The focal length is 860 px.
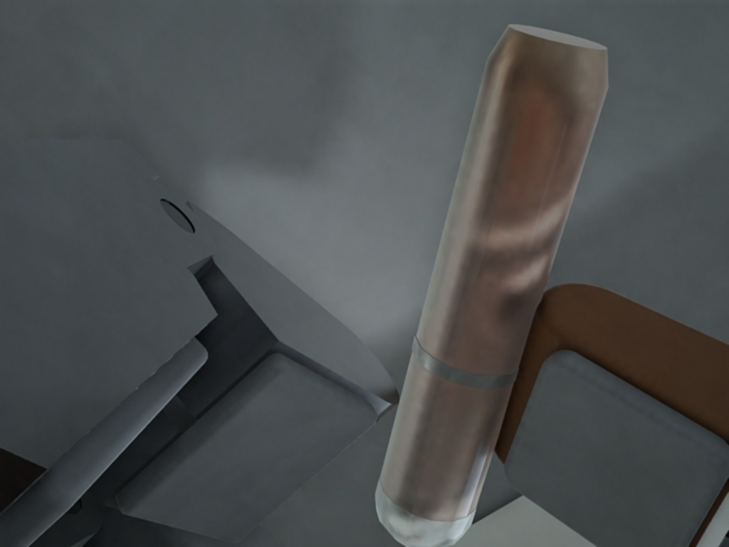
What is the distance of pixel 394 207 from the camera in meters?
0.17

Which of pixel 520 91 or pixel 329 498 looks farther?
pixel 329 498

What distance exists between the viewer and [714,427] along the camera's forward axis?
0.316ft

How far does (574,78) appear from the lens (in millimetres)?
96

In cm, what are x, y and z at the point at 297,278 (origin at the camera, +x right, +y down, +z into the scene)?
(-1.4, 0.1, 17.3)

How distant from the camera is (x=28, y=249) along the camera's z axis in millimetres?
60

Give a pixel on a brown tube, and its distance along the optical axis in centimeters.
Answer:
(469,393), 11.2 centimeters

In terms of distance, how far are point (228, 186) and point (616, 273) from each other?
0.09 m

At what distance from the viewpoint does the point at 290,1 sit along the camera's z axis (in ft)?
0.48

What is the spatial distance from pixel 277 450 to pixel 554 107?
5.1cm

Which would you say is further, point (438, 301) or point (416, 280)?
point (416, 280)

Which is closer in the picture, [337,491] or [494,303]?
[494,303]

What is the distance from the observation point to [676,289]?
0.635ft

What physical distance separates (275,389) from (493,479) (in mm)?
129

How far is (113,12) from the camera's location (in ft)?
0.47

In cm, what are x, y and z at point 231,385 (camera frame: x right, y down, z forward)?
(-1.5, 1.2, 9.4)

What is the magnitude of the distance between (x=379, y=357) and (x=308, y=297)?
0.07 m

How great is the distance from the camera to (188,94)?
152mm
